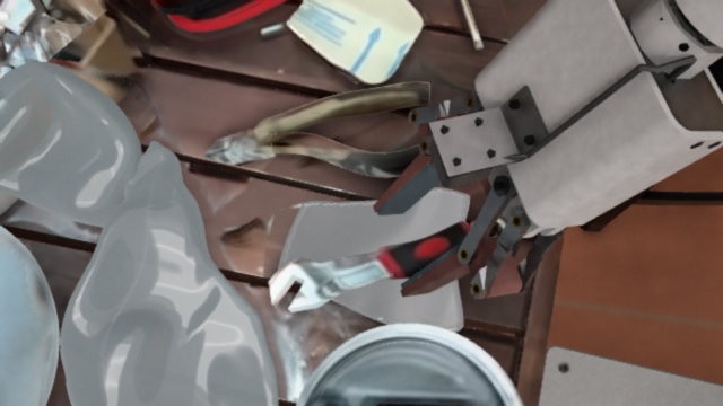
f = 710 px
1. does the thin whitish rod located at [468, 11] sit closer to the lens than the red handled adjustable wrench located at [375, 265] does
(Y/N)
N
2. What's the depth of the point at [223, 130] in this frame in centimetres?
49.4
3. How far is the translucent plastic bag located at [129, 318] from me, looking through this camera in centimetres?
40.4
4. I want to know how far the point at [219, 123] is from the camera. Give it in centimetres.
49.6
